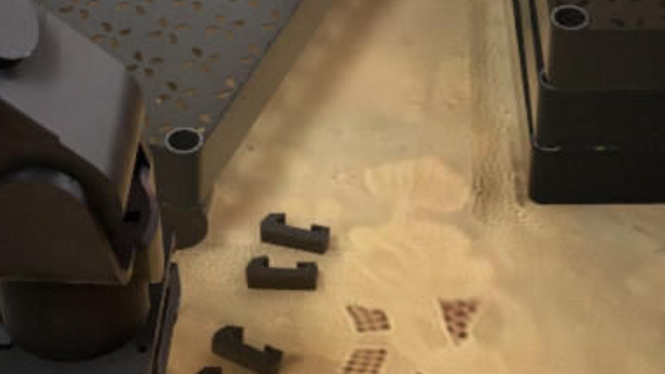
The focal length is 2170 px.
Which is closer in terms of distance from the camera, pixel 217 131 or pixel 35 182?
pixel 35 182

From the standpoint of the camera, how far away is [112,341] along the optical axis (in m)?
0.816

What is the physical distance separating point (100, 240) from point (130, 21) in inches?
14.07

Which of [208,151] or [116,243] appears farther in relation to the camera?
[208,151]

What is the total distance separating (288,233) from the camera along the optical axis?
1.021 meters

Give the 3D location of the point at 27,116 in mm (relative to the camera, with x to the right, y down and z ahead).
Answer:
(-104, -24, 736)

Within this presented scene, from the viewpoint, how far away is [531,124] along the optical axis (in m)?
1.038

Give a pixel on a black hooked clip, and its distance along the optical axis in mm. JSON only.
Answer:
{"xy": [278, 280], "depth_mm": 1002}

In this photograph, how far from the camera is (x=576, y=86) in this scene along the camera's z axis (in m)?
0.999

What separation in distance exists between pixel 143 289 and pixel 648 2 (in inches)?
13.40

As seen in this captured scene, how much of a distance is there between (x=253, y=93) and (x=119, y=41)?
95 millimetres

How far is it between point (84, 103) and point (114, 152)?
0.066 ft

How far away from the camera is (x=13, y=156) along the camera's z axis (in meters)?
0.747

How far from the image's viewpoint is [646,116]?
1.012m

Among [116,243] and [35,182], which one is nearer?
[35,182]

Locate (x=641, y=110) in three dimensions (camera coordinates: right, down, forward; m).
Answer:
(0.144, -0.035, 1.010)

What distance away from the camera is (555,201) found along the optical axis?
1049mm

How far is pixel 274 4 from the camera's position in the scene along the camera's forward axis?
111.3 centimetres
